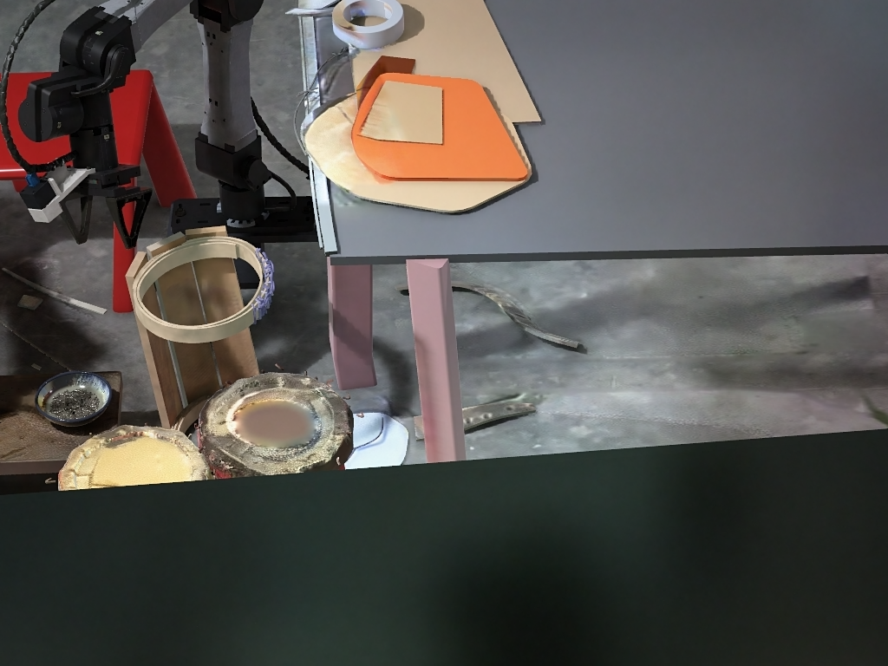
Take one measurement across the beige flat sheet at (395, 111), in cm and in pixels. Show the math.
True size ≈ 8.5 cm
Opposite edges: (370, 109), (442, 115)
Size in pixels = √((442 − 370)² + (115 − 109)²) = 72 px
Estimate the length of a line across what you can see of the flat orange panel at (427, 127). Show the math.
True size ≈ 17.7 cm
Opposite edges: (352, 127), (503, 127)
Size in pixels = 503 − 352 = 151 px
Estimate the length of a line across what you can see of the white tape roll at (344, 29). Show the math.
True size ≈ 8.7 cm
Opposite edges: (333, 24), (403, 24)
Size in pixels = 403 − 333 = 70 px
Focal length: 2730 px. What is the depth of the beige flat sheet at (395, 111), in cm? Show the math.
Depth = focal length × true size ÷ size in pixels = 2730 × 8.5 ÷ 72 = 322.3 cm
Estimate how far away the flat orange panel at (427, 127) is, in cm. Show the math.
Depth = focal length × true size ÷ size in pixels = 2730 × 17.7 ÷ 151 = 320.0 cm
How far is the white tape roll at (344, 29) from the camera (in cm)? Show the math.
Depth = focal length × true size ÷ size in pixels = 2730 × 8.7 ÷ 70 = 339.3 cm
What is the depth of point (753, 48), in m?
3.319
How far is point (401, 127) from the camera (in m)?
3.188
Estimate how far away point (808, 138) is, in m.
3.173
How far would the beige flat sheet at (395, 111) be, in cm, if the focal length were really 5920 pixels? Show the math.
Depth = focal length × true size ÷ size in pixels = 5920 × 8.5 ÷ 72 = 698.9 cm
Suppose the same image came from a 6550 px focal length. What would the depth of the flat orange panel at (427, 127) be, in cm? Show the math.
Depth = focal length × true size ÷ size in pixels = 6550 × 17.7 ÷ 151 = 767.8 cm
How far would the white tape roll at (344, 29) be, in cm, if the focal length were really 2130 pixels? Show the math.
Depth = focal length × true size ÷ size in pixels = 2130 × 8.7 ÷ 70 = 264.7 cm
